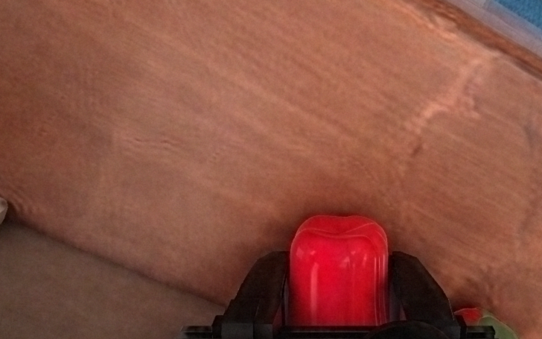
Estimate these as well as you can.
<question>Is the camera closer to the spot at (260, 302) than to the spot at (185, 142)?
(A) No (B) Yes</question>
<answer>B</answer>
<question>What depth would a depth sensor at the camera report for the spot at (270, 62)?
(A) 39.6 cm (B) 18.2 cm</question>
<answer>B</answer>
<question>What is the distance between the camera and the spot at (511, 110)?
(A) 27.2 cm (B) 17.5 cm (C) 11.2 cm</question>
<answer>B</answer>
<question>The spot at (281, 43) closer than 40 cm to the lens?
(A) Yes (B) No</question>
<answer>A</answer>
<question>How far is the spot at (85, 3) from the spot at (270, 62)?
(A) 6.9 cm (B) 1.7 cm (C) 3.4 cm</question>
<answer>A</answer>
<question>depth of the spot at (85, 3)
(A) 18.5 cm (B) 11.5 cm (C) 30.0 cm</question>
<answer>A</answer>
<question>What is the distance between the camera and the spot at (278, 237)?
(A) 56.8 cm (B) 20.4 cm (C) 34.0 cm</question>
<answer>B</answer>
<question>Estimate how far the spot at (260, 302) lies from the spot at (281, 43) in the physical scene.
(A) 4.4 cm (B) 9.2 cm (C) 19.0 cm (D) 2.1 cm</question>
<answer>B</answer>
